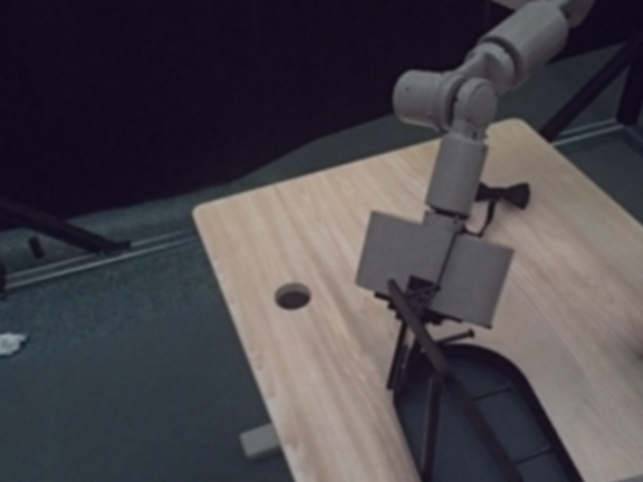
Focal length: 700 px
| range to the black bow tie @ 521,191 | 106 centimeters. |
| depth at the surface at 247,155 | 219 centimeters. |
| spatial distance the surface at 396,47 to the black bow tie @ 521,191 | 138 centimeters. |
